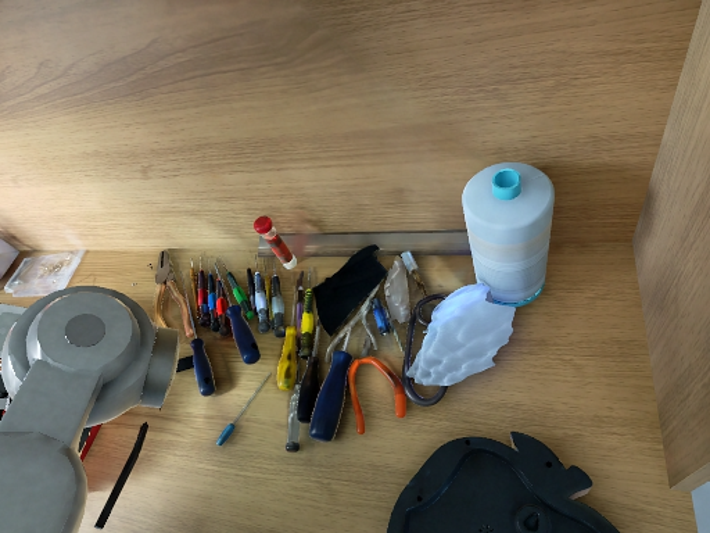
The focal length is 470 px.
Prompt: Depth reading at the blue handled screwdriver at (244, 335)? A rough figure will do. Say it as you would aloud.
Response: sixty centimetres

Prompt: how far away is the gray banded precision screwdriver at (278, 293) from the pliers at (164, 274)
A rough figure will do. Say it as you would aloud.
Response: twenty centimetres

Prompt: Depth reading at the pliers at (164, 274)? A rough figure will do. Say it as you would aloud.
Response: seventy-two centimetres

